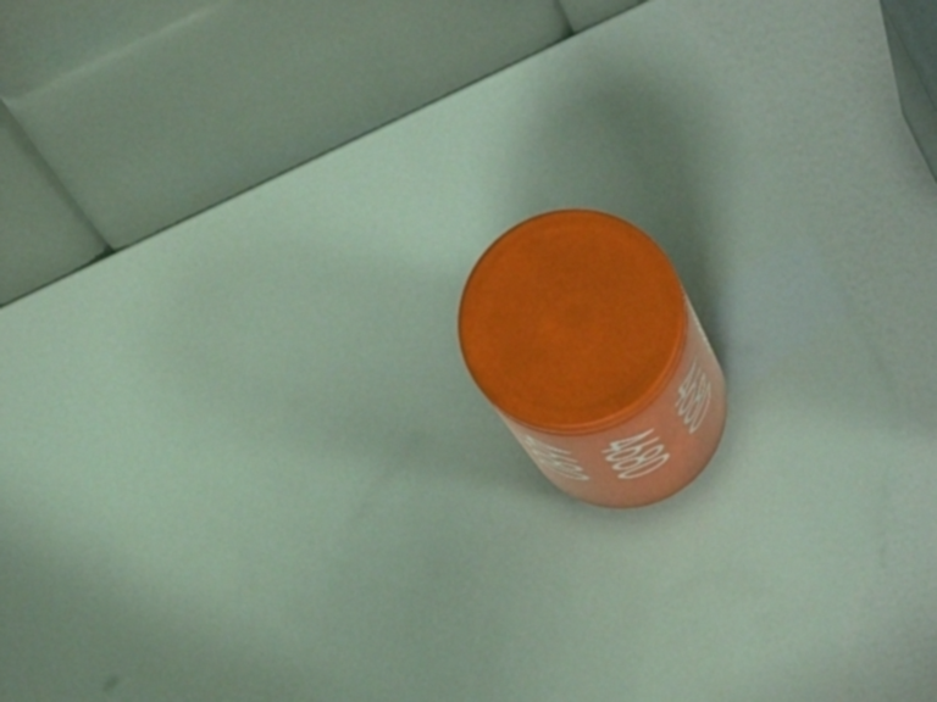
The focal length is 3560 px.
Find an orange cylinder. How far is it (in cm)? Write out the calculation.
Location: (575, 321)
Edge pixels: (495, 409), (693, 310)
Apparent span = sqrt((693 - 495)**2 + (409 - 310)**2) = 221 px
Real span ~ 4.5 cm
Distance = focal length * real span / apparent span = 3560 * 4.5 / 221 = 72.5 cm
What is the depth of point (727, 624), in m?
0.773
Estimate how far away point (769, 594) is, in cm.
77.3
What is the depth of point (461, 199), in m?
0.807
